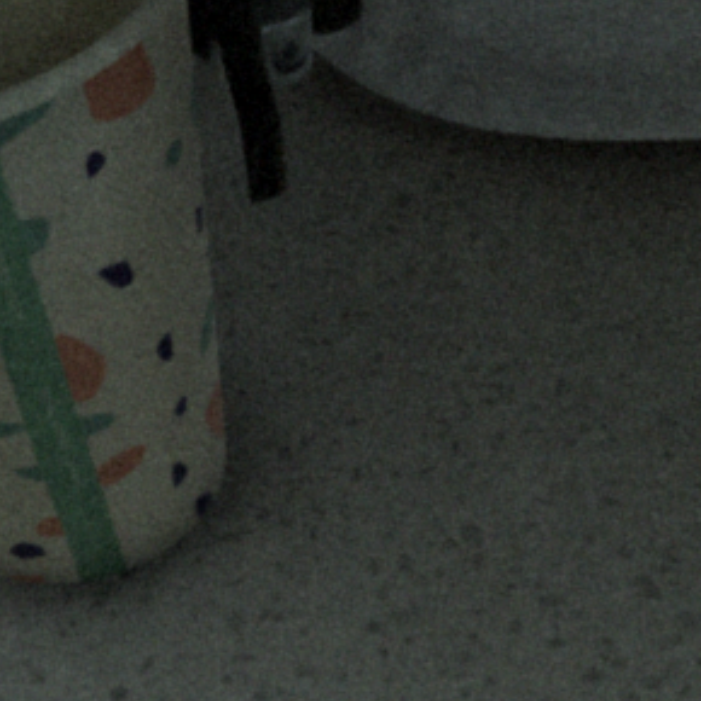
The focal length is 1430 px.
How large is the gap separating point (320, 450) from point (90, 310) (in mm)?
79

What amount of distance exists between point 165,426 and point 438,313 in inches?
3.40

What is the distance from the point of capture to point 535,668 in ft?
0.803

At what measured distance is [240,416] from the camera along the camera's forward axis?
30.1 cm

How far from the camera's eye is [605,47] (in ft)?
1.278

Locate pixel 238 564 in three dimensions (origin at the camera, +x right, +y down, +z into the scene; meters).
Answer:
(-0.021, 0.041, 0.270)

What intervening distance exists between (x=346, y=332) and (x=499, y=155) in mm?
72

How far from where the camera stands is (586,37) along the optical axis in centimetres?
39.4

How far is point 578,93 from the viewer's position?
36.6 cm

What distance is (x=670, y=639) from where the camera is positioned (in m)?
0.247

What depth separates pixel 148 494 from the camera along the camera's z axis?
0.261m

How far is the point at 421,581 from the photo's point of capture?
0.262 m

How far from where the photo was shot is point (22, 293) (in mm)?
216

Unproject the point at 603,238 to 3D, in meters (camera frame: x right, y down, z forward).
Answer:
(0.056, -0.025, 0.333)

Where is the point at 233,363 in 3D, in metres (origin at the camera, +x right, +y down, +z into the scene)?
(-0.026, 0.003, 0.314)
